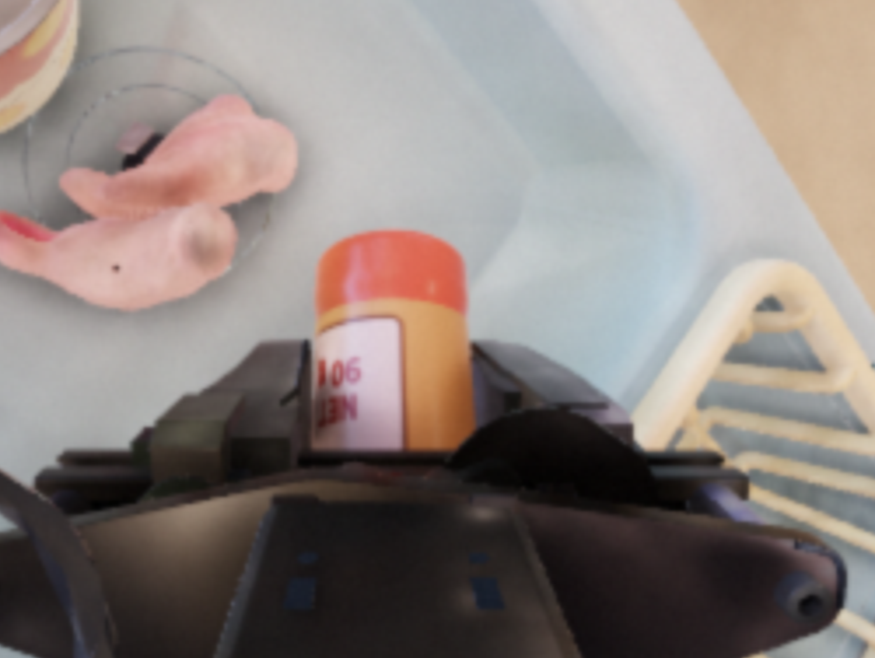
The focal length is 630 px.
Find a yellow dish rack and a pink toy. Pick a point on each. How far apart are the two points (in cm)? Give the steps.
Yellow dish rack: at (677, 383), depth ≈ 14.5 cm
Pink toy: at (176, 197), depth ≈ 14.1 cm
Difference across the image ≈ 12.1 cm
Depth difference = 14.5 − 14.1 = 0.4 cm
Total distance = √(difference across the image² + depth difference²) = √(12.1² + 0.4²) = 12.1 cm
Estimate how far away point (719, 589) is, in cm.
7.1
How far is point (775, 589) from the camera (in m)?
0.07
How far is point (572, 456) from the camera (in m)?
0.08
